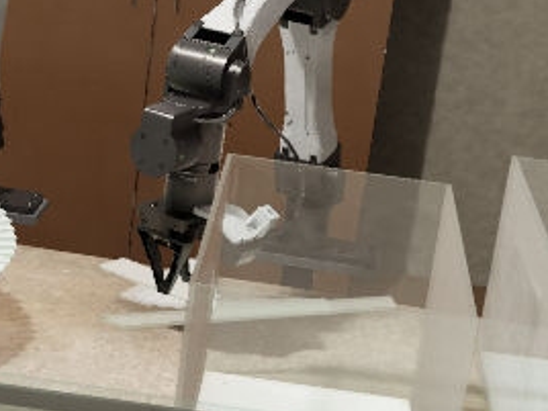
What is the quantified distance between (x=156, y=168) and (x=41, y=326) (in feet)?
0.79

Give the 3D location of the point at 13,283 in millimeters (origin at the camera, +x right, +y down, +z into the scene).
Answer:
(-306, 91, 1806)

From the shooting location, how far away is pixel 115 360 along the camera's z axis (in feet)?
5.37

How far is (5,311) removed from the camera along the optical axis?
5.653ft

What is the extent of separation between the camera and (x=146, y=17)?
3.61m

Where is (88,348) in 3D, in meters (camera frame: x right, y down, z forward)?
(-0.200, 0.154, 1.658)

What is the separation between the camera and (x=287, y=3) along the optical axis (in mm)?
1756

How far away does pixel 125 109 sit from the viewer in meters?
3.68

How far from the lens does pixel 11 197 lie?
2067 millimetres

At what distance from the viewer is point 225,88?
5.367ft

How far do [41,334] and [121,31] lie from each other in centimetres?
202.7

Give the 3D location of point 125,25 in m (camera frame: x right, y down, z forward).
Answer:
(-0.349, -0.424, 3.620)

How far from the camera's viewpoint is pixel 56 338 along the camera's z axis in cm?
167.3

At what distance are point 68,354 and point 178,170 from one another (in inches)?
9.07

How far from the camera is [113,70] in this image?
3.66 meters

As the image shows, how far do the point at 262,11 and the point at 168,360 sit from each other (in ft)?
1.31
